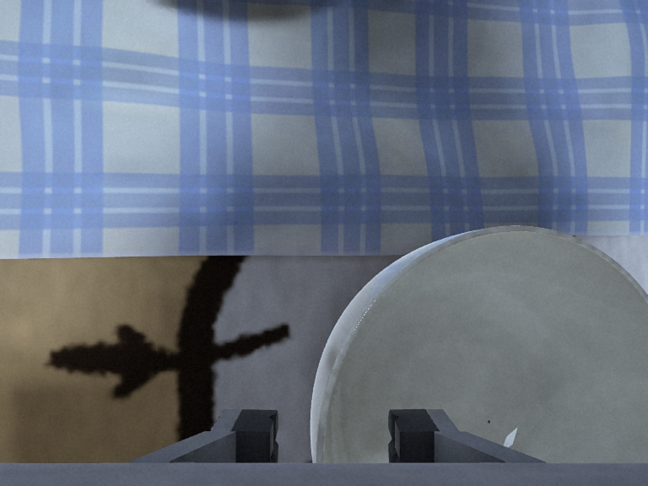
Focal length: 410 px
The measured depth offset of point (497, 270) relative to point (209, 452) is 3.5 inches.
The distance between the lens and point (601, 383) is 7.0 inches.
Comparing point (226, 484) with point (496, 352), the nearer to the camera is point (226, 484).
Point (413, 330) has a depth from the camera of 7.3 inches.
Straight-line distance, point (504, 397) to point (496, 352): 0.9 inches.
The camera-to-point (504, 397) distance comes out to 7.7 inches.
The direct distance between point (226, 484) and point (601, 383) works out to 7.1 inches.
